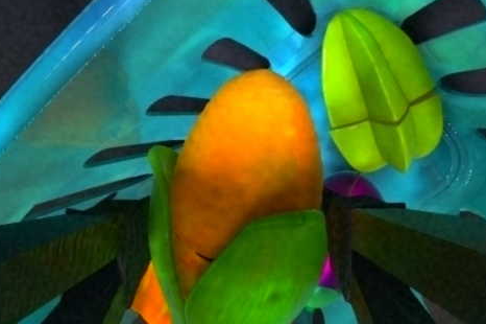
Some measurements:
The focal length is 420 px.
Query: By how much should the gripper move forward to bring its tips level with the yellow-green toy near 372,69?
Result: Something like 2.2 in.
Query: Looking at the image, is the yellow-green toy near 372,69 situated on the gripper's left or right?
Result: Right, judging by the image.
